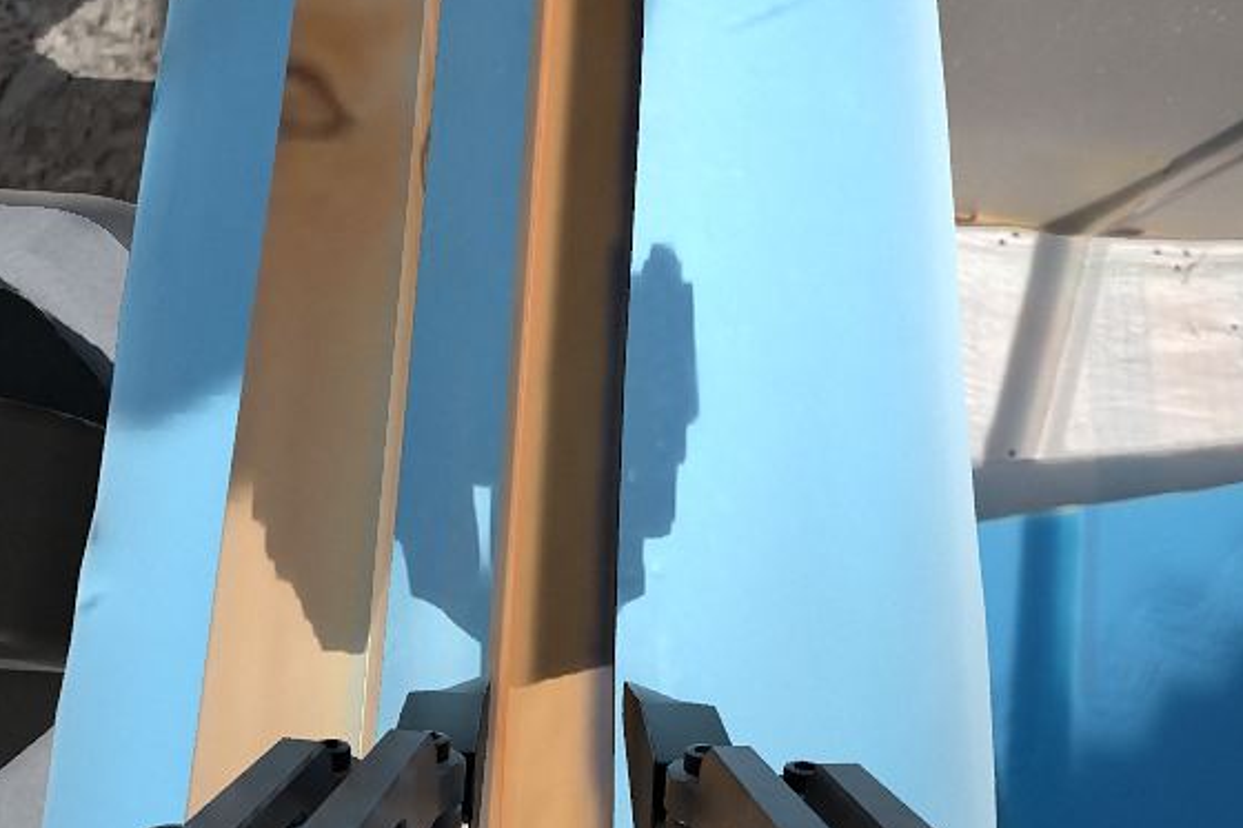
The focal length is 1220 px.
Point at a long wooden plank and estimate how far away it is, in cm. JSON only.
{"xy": [294, 591], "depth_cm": 22.3}
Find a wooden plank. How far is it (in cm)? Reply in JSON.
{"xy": [547, 380], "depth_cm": 21.6}
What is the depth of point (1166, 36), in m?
0.69
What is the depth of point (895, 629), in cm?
28.7
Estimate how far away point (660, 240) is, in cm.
28.1
